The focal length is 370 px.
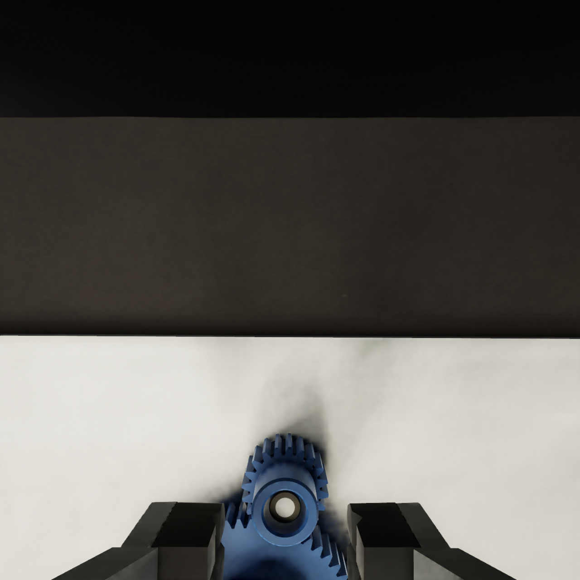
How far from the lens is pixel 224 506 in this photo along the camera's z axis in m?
0.106

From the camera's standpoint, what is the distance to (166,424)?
106mm

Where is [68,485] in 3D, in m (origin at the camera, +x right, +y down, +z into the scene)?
(-0.062, 0.055, 0.106)

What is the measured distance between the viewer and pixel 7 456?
4.16 inches

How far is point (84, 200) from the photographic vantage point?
11.5 cm

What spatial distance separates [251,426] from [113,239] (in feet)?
0.229

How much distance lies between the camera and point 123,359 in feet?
0.351

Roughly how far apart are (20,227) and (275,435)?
0.326ft

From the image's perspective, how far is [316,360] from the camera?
108 mm

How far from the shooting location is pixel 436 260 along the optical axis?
0.380 feet

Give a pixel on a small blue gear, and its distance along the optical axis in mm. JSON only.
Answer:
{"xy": [310, 477], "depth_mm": 94}

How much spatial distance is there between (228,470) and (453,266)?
9.0 centimetres

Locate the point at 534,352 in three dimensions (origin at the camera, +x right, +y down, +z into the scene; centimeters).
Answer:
(7.1, 1.8, 10.8)

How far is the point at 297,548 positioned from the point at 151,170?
0.375ft

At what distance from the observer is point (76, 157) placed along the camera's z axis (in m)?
0.116
